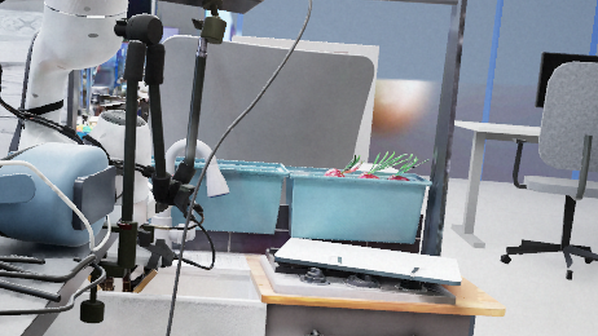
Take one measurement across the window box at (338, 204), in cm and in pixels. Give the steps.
Real size ≈ 24.9 cm
Edge pixels: (286, 201), (421, 209)
Size in pixels = sqrt((421 - 286)^2 + (209 - 201)^2) = 135 px
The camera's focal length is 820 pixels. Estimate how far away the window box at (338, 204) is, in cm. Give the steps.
Depth = focal length * real size / size in pixels = 820 * 24.9 / 135 = 151.2 cm
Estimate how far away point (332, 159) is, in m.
1.968
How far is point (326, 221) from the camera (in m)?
1.509
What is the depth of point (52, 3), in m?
1.044
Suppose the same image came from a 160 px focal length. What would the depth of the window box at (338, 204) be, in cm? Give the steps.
Depth = focal length * real size / size in pixels = 160 * 24.9 / 135 = 29.5 cm
